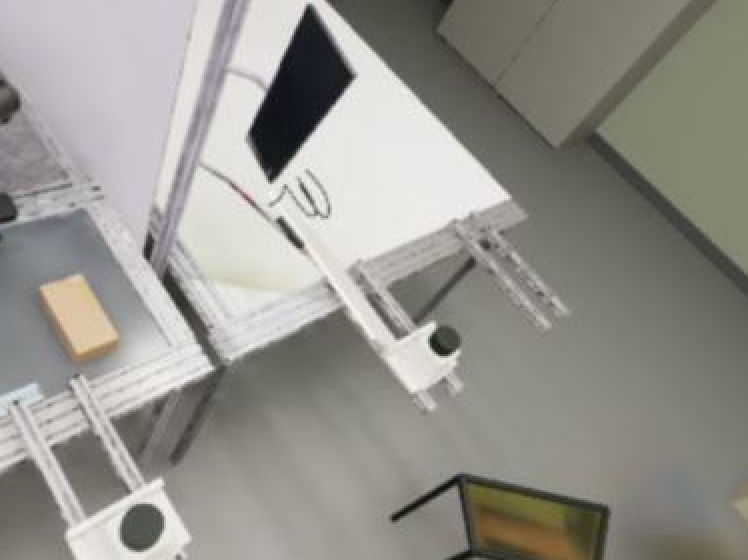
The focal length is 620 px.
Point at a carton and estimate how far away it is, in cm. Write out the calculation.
Position in the image: (65, 313)
Endpoints: (56, 280), (99, 355)
Size in pixels = √((99 - 56)² + (355 - 280)²) = 86 px
True size ≈ 18.9 cm
Depth = focal length × true size / size in pixels = 620 × 18.9 / 86 = 136.3 cm
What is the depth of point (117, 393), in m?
1.272
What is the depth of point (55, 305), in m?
1.275
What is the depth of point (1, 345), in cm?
123.3
